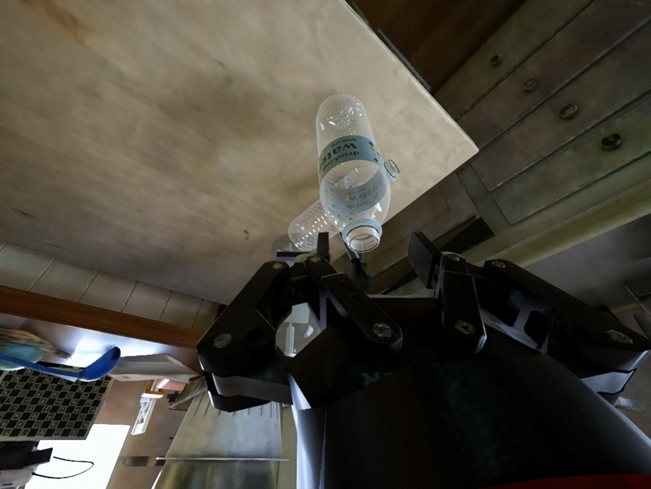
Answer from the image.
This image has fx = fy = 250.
Prompt: So how far is the blue utensil @ column 105, row 365 from the water bottle @ column 359, row 210? Use a full sentence.
Response: The Euclidean distance from the blue utensil @ column 105, row 365 to the water bottle @ column 359, row 210 measures 52.6 cm.

Prompt: How wide should I open the fingers to get around the water bottle @ column 359, row 210? Use a full sentence.
Response: The water bottle @ column 359, row 210 is roughly 5.8 cm across.

